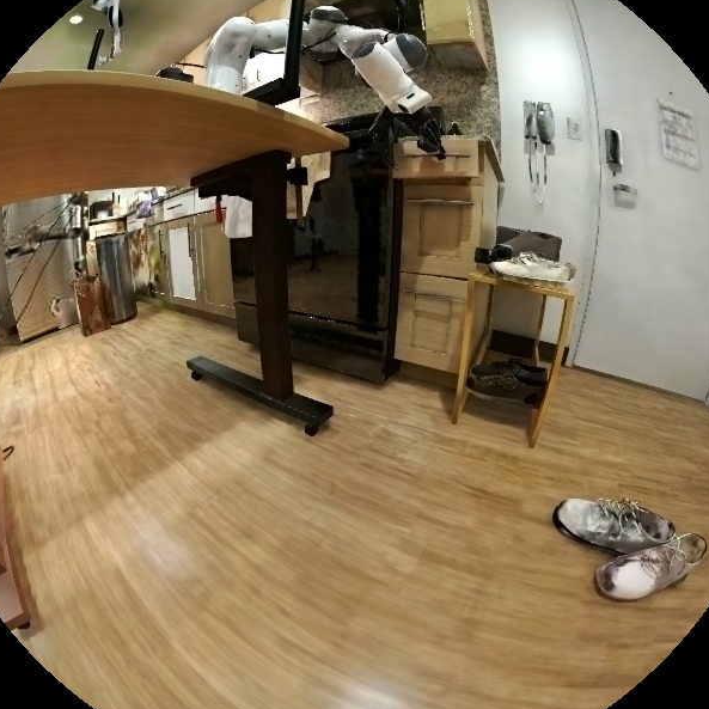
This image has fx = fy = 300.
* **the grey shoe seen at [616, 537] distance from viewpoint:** 0.376 meters
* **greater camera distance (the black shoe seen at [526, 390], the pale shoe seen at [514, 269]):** the black shoe
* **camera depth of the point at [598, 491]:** 0.563 meters
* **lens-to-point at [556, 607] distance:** 0.326 meters
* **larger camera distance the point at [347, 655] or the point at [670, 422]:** the point at [670, 422]
